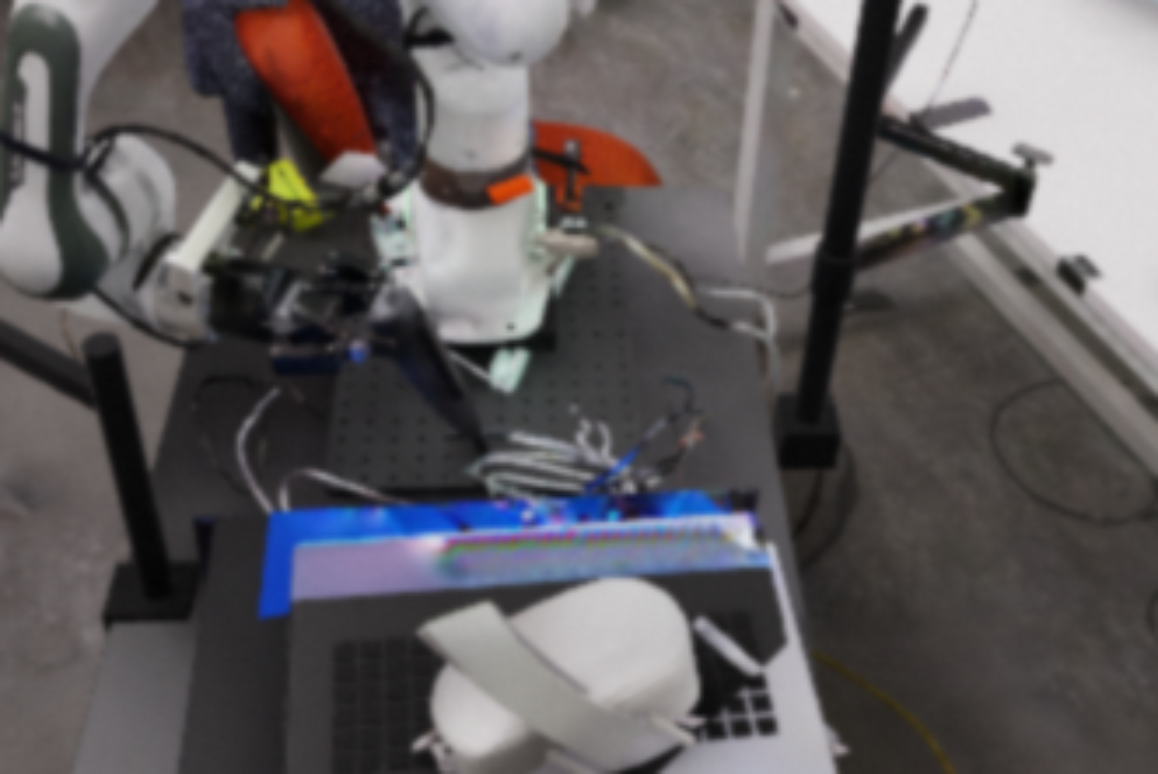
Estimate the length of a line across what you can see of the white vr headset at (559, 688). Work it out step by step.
Real size: about 18.2 cm
Edges: (433, 714), (695, 662)
Size in pixels = sqrt((695 - 433)^2 + (714 - 662)^2) = 267 px
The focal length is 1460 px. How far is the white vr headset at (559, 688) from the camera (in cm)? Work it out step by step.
Depth = focal length * real size / size in pixels = 1460 * 18.2 / 267 = 99.5 cm
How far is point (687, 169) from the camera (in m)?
3.120
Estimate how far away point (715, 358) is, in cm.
155.6
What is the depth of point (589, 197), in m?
1.765
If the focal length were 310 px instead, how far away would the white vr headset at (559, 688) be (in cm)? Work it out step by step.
Depth = focal length * real size / size in pixels = 310 * 18.2 / 267 = 21.1 cm
